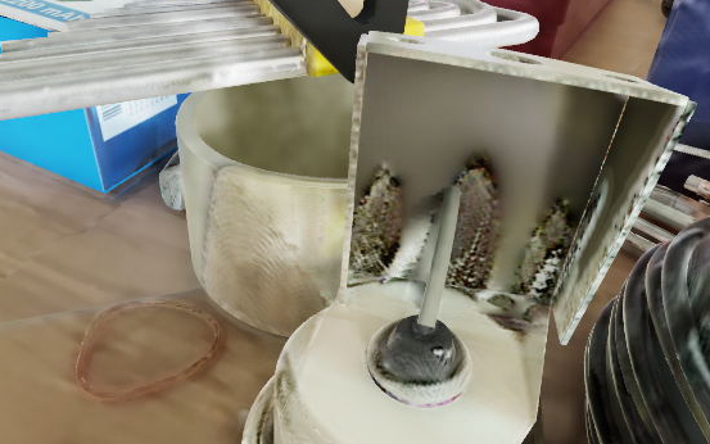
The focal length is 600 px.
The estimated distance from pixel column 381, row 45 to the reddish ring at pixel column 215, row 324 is 0.106m.
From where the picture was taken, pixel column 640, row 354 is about 0.114m away.
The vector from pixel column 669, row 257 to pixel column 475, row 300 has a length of 0.038m.
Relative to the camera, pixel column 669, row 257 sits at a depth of 0.121m.
